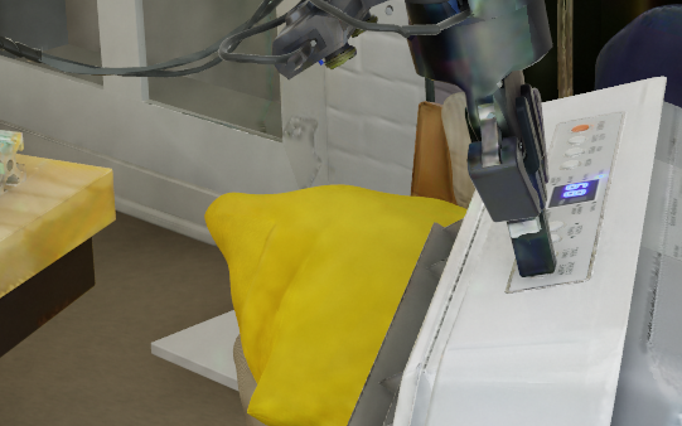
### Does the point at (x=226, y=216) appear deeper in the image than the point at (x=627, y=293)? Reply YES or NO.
YES

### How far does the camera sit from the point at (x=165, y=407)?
2969mm

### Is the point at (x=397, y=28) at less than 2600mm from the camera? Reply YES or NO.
YES

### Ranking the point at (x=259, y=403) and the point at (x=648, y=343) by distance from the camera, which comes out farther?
the point at (x=259, y=403)

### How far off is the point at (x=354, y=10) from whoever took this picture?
1107mm

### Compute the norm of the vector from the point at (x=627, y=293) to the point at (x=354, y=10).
214mm

